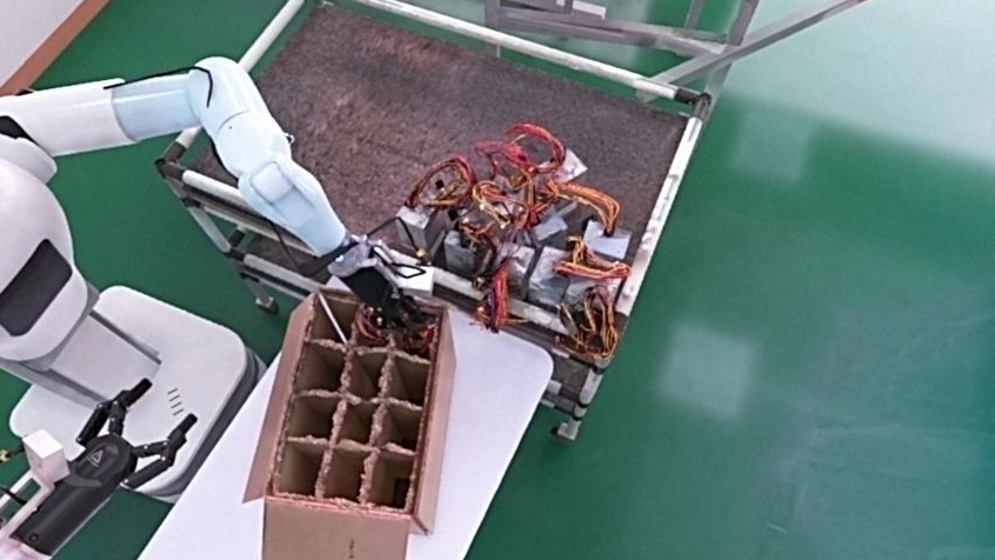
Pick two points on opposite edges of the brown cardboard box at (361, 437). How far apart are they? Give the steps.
Actual size ≈ 35.8 cm
Endpoints: (263, 422), (444, 450)
Size in the image = √((444 - 263)² + (450 - 422)²) = 183 px
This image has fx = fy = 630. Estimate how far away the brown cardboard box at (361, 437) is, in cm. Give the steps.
Distance = focal length × actual size / size in the image = 630 × 35.8 / 183 = 123.2 cm
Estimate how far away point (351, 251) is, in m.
1.007
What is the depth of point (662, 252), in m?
2.234
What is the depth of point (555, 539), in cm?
182.5
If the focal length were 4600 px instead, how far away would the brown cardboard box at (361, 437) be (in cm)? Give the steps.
Distance = focal length × actual size / size in the image = 4600 × 35.8 / 183 = 899.9 cm
